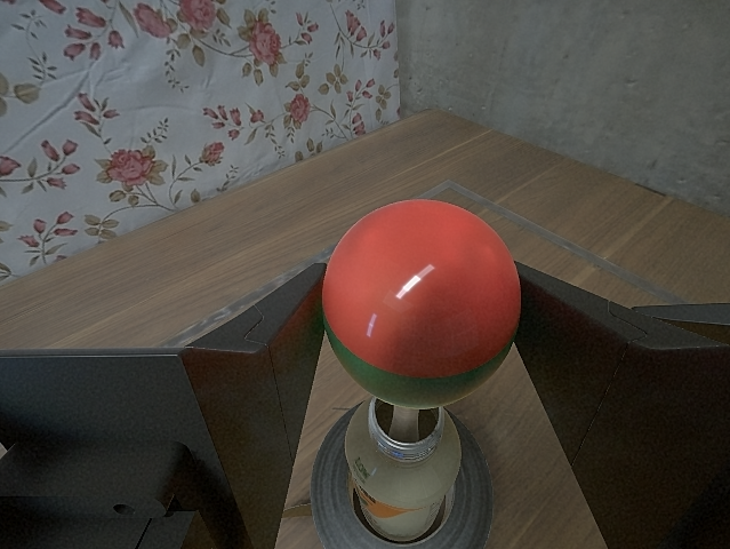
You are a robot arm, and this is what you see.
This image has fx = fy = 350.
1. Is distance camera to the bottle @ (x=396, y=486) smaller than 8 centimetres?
no
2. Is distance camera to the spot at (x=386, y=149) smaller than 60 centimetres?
no
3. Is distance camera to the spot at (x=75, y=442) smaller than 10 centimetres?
yes
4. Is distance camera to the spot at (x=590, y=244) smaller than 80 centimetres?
yes
